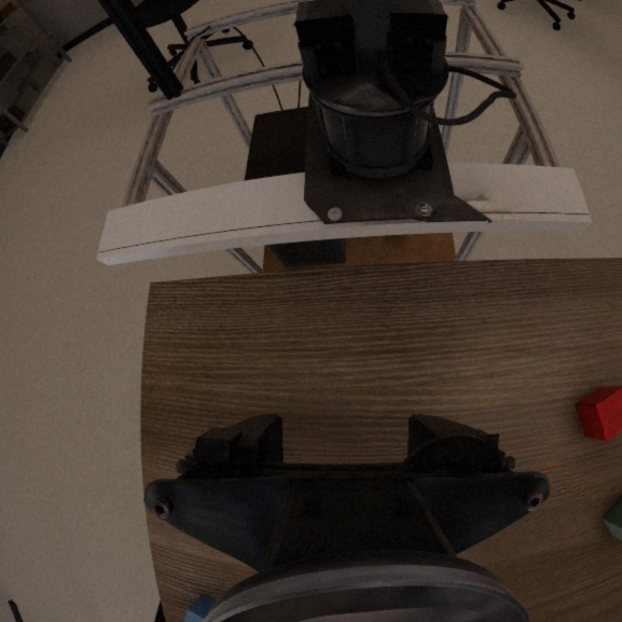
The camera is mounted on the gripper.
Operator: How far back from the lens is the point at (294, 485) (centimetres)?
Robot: About 6.5 centimetres
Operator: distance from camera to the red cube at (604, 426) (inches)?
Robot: About 5.9 inches
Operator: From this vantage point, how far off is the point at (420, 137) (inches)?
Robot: About 8.7 inches
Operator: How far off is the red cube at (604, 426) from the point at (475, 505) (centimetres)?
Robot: About 18.1 centimetres
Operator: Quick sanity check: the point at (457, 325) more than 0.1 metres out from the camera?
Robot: Yes
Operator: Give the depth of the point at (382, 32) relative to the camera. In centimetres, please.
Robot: About 13.9 centimetres
